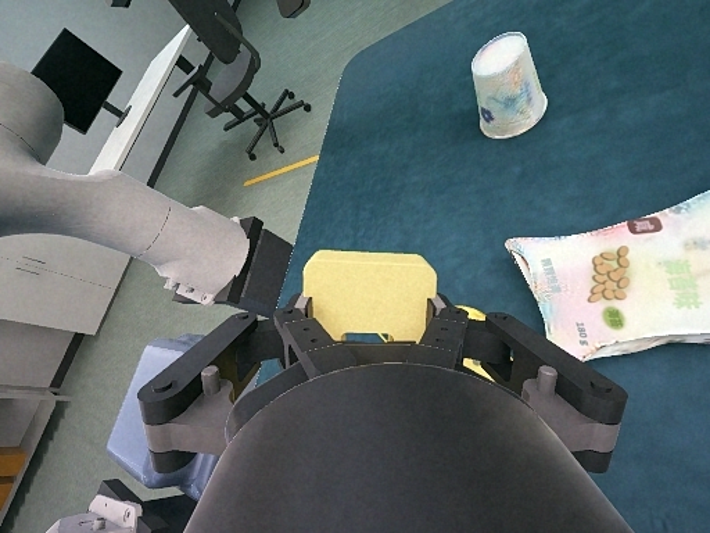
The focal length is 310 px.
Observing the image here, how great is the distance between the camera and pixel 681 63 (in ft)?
0.96

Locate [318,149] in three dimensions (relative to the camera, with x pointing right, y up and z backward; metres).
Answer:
(-0.239, 0.762, -2.001)

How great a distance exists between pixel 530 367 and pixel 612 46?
425 millimetres

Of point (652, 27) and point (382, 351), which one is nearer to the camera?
point (382, 351)

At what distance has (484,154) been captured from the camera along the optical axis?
14.94 inches

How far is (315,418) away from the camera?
0.04m

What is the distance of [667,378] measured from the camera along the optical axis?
0.22m

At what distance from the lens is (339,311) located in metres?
0.16

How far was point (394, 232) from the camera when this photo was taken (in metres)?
0.41

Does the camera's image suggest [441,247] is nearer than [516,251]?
No

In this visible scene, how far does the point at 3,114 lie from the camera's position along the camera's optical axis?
1.133ft

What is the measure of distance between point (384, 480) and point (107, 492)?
0.74 meters

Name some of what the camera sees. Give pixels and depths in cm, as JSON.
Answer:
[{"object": "white paper cup", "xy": [506, 86], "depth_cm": 31.7}]

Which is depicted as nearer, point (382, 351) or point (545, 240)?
point (382, 351)

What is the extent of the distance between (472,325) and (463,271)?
0.21 m

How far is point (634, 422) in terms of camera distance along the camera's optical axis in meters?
0.22

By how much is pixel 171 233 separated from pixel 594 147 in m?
0.56

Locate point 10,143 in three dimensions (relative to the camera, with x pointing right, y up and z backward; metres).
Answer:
(-0.384, 0.137, -0.342)
